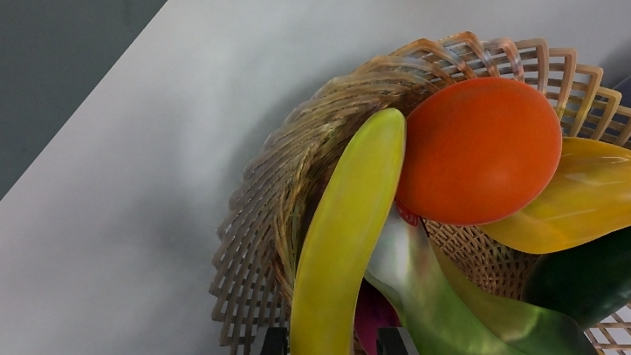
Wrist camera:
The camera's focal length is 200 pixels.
How far does the camera sit from the yellow banana at 335,281?
[A] 13.4 centimetres
[B] 29.8 centimetres
[C] 20.0 centimetres
[D] 9.0 centimetres

D

Checking: how far is the orange fruit at 498,152 from my camera right now?
[A] 3.7 centimetres
[B] 7.0 centimetres

B

What depth would a depth sensor at the camera report for the wicker basket at 321,118?
[A] 18.4 centimetres
[B] 10.1 centimetres

B

What's the distance from my viewpoint to the point at 339,189?
[A] 4.6 centimetres
[B] 18.5 centimetres
[C] 9.2 centimetres
[D] 2.3 centimetres

C

Is the point at 304,131 less than 4.4 centimetres from the camera?
[A] Yes
[B] No

B

